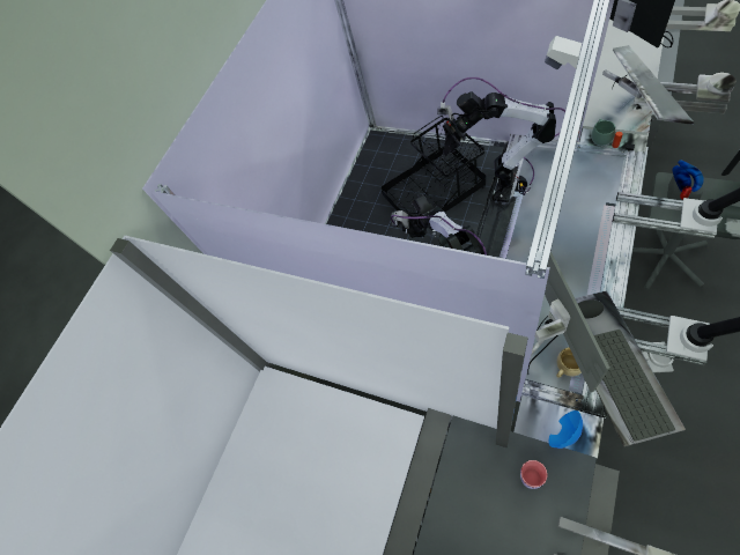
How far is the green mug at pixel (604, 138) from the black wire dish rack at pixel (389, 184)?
About 98 centimeters, straight-line.

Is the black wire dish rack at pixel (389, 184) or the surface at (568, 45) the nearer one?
the surface at (568, 45)

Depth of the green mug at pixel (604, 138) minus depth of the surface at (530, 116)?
34 centimeters, approximately.

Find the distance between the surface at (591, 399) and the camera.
Close to 179 centimeters.

